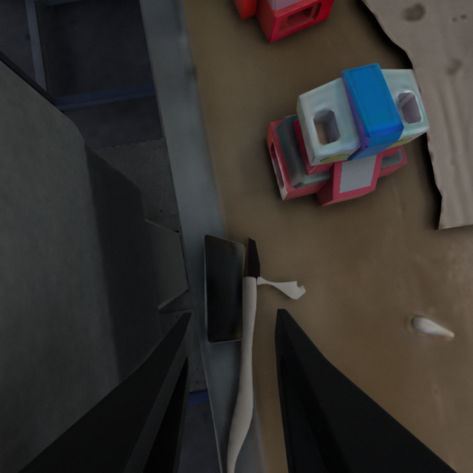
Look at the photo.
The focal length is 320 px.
Query: Which way is the point at (220, 353) from the fingertips, left or right, and how far?
Result: Left 0.6 centimetres.
Query: Determine how far the end effector tips are from the point at (399, 10).
Result: 15.1 centimetres.
Query: How far must you still advance to be level with the point at (220, 353)?
Result: 0.5 centimetres.
Query: Calculate the tool-frame translation, excluding approach, that aligns the gripper with the point at (214, 41).
Result: Left 0.9 centimetres, then up 8.8 centimetres.
